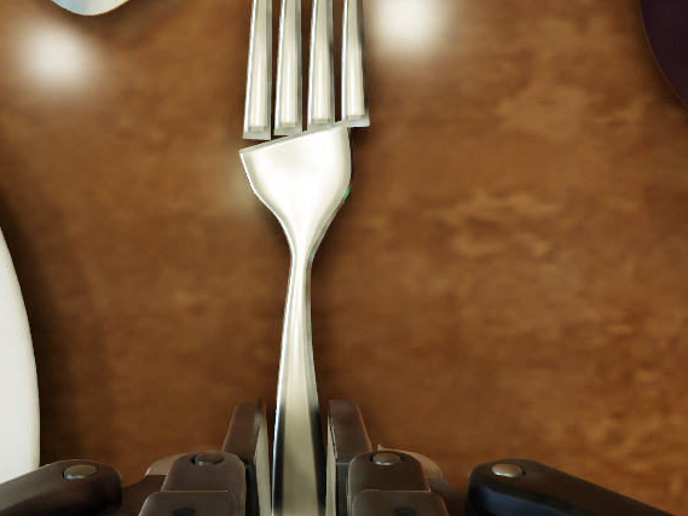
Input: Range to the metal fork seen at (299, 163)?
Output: 166 mm
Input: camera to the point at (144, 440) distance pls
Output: 184 mm
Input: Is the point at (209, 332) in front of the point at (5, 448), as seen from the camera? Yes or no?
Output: no
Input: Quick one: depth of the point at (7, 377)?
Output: 150 mm
